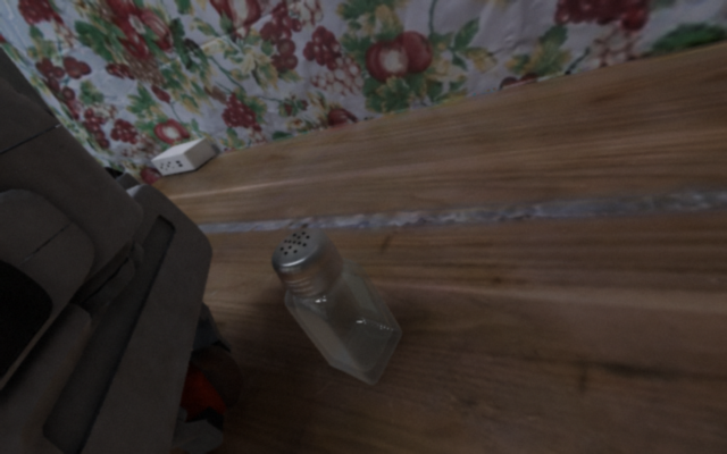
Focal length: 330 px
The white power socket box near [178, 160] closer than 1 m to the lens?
Yes
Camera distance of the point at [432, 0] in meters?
Somewhere near 0.409 m.
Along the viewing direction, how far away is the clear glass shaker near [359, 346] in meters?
Approximately 0.178 m.
